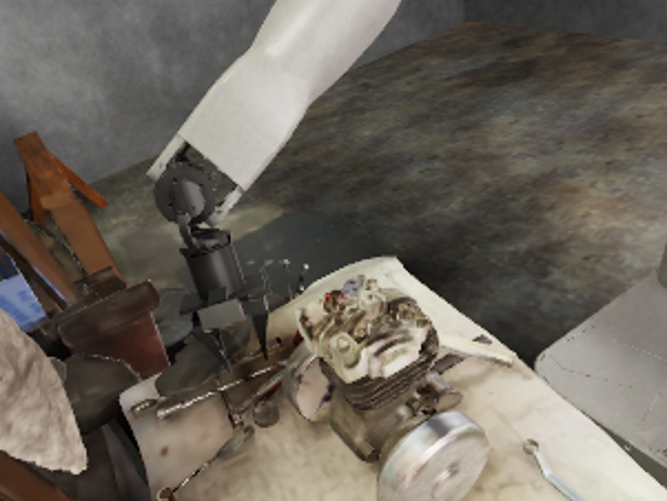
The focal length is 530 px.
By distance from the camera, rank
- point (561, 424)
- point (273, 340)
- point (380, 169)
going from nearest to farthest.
1. point (561, 424)
2. point (273, 340)
3. point (380, 169)

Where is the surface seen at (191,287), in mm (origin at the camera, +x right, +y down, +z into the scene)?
(-413, 109, 1507)

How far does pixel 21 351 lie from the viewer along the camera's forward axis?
0.338m

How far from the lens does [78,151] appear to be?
2184mm

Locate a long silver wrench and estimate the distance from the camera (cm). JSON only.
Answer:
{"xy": [566, 491], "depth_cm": 53.3}

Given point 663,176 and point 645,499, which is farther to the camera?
point 663,176

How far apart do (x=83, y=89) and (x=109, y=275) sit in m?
1.177

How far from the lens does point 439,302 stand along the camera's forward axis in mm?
814

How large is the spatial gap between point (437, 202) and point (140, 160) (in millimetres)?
1381

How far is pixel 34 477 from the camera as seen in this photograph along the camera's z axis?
1.661ft

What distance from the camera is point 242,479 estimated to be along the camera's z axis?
0.608 meters

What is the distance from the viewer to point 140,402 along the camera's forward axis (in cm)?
71.5

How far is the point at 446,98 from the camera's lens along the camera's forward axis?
90.35 inches

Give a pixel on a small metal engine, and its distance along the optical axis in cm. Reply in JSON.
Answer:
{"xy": [444, 457], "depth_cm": 47.8}

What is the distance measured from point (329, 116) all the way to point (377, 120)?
0.247 meters

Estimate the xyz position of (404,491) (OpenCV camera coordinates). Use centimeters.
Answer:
(6.3, 21.7, 46.3)

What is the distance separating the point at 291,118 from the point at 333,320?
0.223m

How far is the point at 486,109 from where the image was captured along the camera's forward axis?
7.001 feet
